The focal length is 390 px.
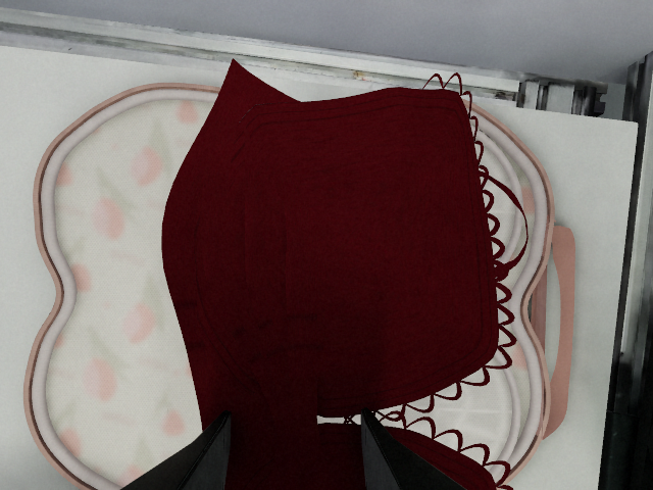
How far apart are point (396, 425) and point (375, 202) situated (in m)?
0.220

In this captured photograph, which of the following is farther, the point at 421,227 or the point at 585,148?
the point at 585,148

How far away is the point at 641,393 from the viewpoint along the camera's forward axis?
1.076 feet

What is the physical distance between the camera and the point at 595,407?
324 millimetres

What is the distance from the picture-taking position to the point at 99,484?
0.283 metres

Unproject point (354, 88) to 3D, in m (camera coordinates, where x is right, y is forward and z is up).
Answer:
(0.023, 0.334, 0.132)

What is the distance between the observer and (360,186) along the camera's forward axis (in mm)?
154

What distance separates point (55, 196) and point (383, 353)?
0.275 meters

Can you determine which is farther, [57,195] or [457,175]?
[57,195]

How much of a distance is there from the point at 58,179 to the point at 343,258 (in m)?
0.256

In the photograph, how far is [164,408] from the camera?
30.0 centimetres

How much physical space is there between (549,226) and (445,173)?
201 millimetres

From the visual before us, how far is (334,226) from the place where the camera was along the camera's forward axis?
0.501ft

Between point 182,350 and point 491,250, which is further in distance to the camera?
point 182,350

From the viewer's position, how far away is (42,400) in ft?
0.911

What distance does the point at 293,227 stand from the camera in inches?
5.93

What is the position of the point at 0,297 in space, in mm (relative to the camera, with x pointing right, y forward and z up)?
(-277, 322, -45)
